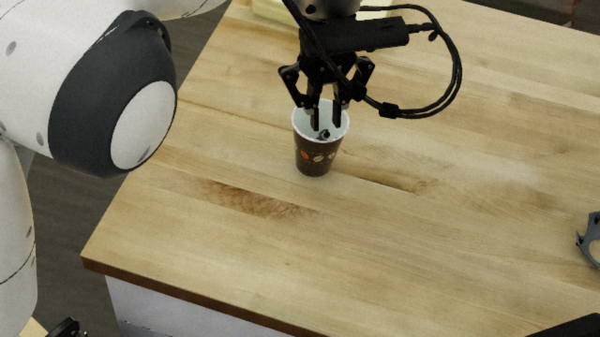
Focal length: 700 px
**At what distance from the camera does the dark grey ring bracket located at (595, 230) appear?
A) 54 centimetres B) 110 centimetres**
B) 110 centimetres

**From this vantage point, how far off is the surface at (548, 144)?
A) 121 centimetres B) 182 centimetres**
A) 121 centimetres

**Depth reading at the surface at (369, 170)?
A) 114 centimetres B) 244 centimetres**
A) 114 centimetres

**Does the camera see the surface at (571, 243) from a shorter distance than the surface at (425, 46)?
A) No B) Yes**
B) Yes

